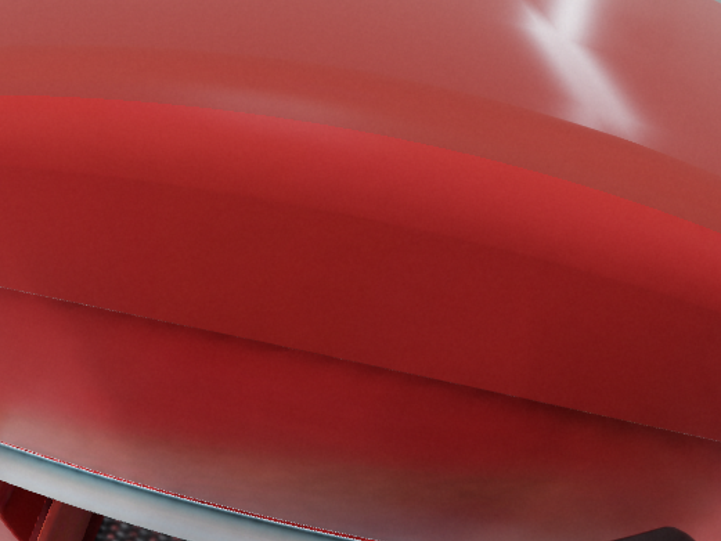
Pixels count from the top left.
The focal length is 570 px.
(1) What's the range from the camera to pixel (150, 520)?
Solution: 9.1 cm or so.
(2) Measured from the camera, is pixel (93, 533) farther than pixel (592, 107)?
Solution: Yep.
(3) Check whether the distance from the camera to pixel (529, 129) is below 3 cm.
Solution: Nope.
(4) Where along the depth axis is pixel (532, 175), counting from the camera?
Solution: It's roughly 4.6 cm from the lens.
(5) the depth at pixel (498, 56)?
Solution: 5.9 cm from the camera.
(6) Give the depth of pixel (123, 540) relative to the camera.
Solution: Approximately 15.3 cm.
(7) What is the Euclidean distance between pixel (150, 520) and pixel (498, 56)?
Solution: My estimate is 9.3 cm.
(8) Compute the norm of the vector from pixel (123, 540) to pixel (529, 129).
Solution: approx 16.8 cm
